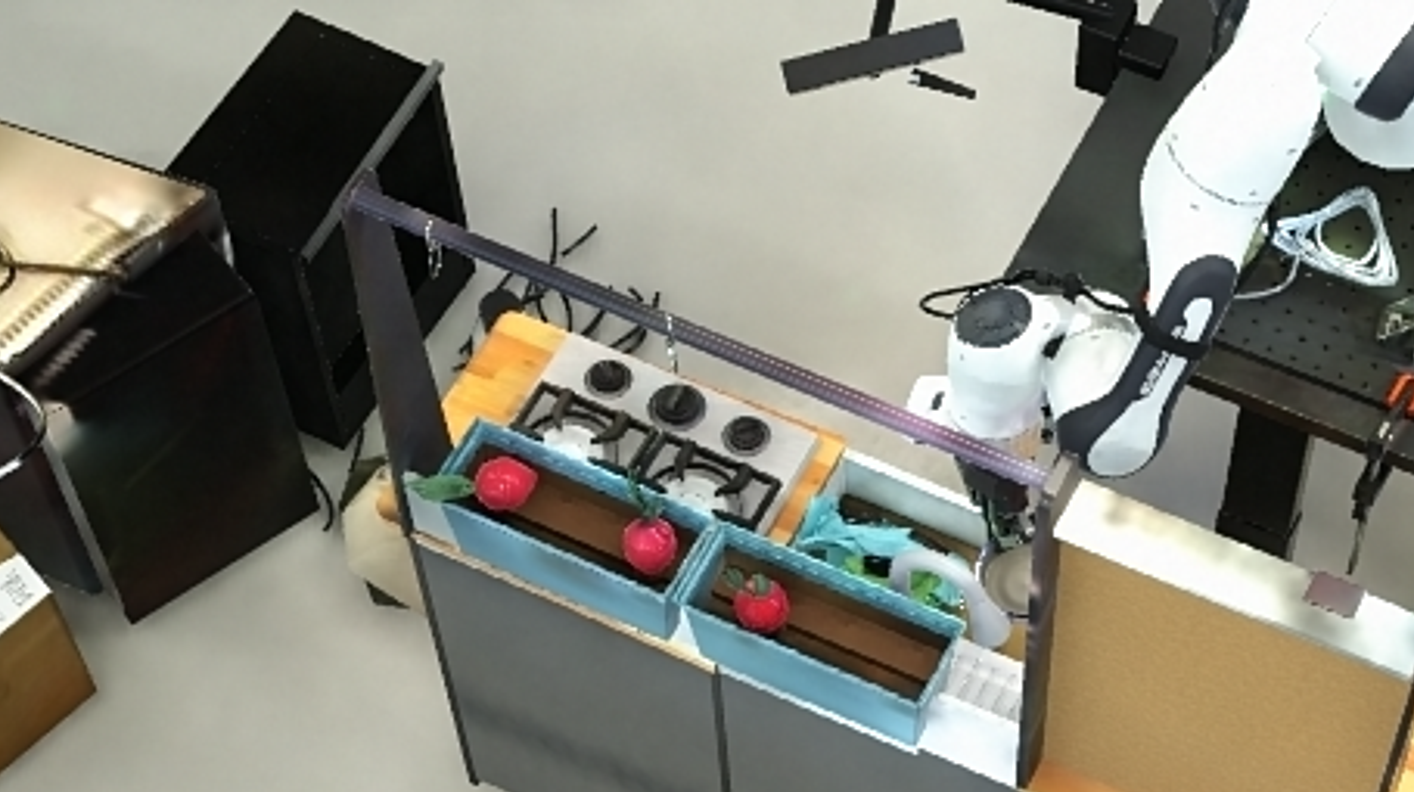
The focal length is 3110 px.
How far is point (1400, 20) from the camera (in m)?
2.58
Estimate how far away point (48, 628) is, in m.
3.54
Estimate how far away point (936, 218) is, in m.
4.06
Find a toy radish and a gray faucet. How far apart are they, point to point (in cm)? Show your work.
Toy radish: pixel (498, 482), depth: about 298.4 cm
Gray faucet: pixel (989, 625), depth: about 293.3 cm
Offset across the image: about 49.0 cm
Depth offset = 298.4 - 293.3 = 5.1 cm
Distance = sqrt(offset across the image^2 + depth offset^2) = sqrt(49.0^2 + 5.1^2) = 49.3 cm
